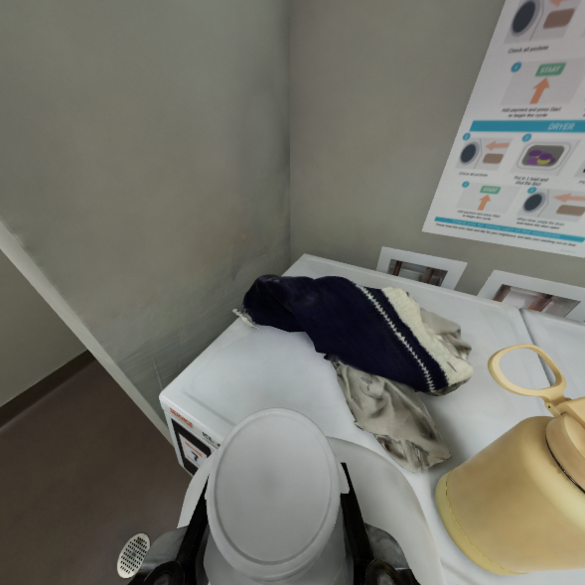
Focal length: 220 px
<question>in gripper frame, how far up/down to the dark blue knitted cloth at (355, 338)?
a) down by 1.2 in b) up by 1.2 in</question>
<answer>a)</answer>
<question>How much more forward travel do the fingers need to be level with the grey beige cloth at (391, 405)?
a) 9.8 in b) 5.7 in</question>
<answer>a)</answer>
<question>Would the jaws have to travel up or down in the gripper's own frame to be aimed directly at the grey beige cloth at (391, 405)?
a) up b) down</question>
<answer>b)</answer>
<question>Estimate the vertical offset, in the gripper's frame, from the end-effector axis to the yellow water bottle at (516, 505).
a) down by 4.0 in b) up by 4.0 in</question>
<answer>a)</answer>
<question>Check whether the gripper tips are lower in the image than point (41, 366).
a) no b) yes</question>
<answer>b)</answer>
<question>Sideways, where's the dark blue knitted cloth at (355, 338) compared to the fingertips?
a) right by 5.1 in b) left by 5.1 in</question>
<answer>a)</answer>
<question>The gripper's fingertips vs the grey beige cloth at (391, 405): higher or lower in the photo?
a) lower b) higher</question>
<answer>a)</answer>
